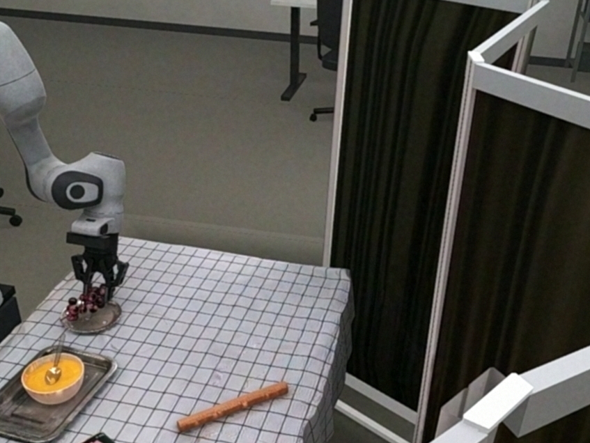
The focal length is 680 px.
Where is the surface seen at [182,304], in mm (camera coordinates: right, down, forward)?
(-280, 207, 1715)

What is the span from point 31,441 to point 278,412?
18.33 inches

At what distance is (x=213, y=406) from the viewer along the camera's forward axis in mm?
1401

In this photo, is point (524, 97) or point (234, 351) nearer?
point (524, 97)

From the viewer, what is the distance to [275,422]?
4.455 ft

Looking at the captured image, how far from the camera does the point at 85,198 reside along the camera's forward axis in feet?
4.997

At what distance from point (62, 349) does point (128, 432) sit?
301 millimetres

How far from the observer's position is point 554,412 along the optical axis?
41.0 centimetres

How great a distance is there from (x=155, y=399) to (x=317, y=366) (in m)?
0.354

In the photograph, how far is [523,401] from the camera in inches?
15.44

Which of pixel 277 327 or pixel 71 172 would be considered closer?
pixel 71 172

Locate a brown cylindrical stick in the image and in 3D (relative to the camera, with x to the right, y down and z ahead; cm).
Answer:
(212, 414), at (-16.4, 38.2, 135.2)

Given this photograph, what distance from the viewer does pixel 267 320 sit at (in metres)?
1.656

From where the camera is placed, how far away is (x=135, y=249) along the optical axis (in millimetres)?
1940

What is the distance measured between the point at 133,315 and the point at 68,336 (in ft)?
0.499

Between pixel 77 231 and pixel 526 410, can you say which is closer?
pixel 526 410

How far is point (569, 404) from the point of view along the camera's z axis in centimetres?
41.4

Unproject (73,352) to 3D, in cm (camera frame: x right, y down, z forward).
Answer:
(-48.6, 28.8, 152.6)
